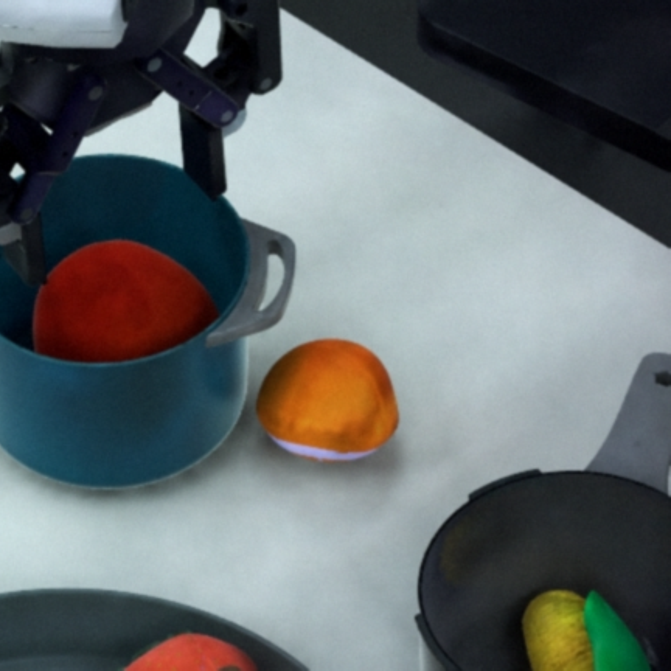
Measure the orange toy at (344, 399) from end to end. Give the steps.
Physical size ≈ 5.4 cm
Edge pixels: (256, 399), (396, 399)
Size in pixels = 396 - 256 = 140 px
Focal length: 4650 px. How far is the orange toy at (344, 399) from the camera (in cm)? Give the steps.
Depth = focal length · physical size / size in pixels = 4650 · 5.4 / 140 = 179.4 cm
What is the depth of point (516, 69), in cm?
194.1
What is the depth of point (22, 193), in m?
1.710
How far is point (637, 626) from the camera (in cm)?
174.2
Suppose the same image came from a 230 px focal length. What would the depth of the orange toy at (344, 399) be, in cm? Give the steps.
Depth = focal length · physical size / size in pixels = 230 · 5.4 / 140 = 8.9 cm
